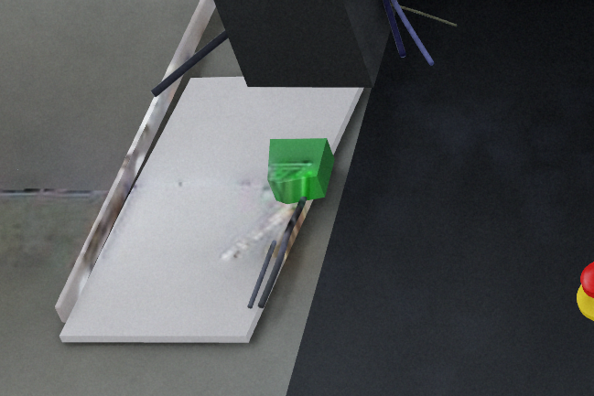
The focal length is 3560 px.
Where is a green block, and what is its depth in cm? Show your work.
Location: (298, 173)
Edge pixels: (268, 171), (332, 171)
Size in the image = 332 - 268 = 64 px
Physical size ~ 7.6 cm
Depth = focal length * physical size / size in the image = 3560 * 7.6 / 64 = 422.8 cm
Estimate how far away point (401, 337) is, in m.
3.733
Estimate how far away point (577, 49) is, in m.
3.925
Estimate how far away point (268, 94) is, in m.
4.202
